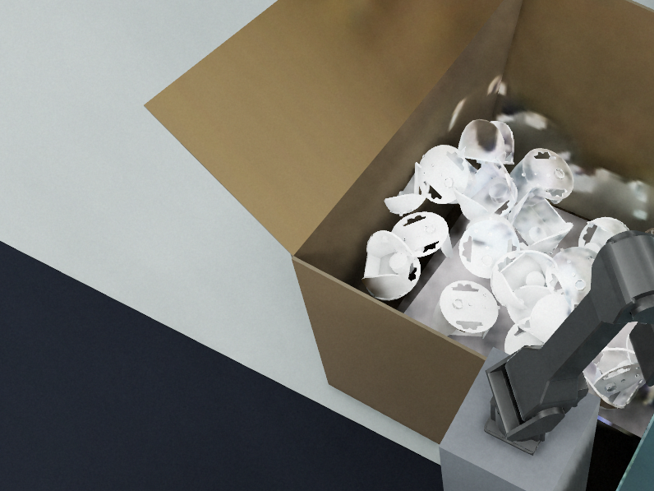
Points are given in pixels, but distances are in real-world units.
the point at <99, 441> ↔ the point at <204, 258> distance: 0.37 m
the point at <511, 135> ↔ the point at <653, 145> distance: 0.24 m
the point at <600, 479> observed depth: 2.38 m
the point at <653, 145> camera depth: 2.60 m
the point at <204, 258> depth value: 2.89 m
